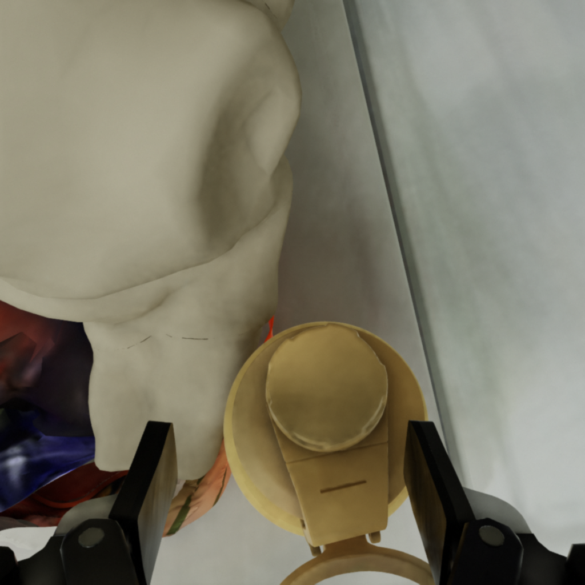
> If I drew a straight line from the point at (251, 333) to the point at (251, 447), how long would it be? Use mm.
73
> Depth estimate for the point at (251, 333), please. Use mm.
243
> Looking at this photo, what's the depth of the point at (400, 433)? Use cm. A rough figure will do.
18
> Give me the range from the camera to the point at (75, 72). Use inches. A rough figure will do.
5
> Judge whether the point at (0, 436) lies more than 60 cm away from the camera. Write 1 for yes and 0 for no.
0
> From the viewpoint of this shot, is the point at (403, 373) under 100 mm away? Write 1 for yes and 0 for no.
0
